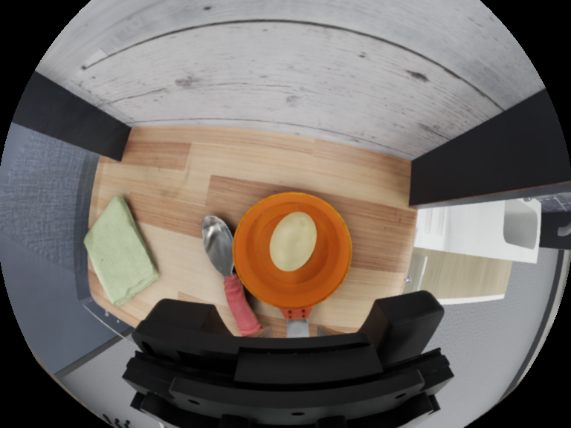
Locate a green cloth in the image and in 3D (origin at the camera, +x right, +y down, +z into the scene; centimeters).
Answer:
(117, 225), at (-18.9, 1.3, 16.8)

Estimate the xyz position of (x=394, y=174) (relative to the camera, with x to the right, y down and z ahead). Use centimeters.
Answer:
(10.3, -3.8, 16.7)

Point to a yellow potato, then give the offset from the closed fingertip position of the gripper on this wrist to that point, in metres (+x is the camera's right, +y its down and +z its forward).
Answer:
(292, 237), offset (-0.003, -0.077, -0.005)

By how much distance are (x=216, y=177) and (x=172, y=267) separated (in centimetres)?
10.0

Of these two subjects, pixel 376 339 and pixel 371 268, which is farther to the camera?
pixel 371 268

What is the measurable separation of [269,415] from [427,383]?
3.4 cm

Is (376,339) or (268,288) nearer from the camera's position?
(376,339)

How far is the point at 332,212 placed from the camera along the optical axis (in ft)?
0.477

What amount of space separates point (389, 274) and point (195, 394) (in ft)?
0.601

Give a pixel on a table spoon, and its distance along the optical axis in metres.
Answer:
[218, 252], 0.166 metres

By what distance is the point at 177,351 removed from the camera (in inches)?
1.36

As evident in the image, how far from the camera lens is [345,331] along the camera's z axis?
16.4 cm

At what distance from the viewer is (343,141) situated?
17.0cm

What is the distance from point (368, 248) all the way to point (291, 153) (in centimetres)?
10.9

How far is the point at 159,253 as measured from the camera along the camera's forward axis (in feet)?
0.569

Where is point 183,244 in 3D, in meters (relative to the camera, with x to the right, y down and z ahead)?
(-0.098, 0.030, 0.173)

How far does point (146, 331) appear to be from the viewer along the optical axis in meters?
0.035

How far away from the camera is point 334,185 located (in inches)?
6.65

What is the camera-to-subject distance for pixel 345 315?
0.540 ft

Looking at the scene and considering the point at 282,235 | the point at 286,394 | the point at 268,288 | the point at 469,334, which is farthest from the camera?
the point at 469,334
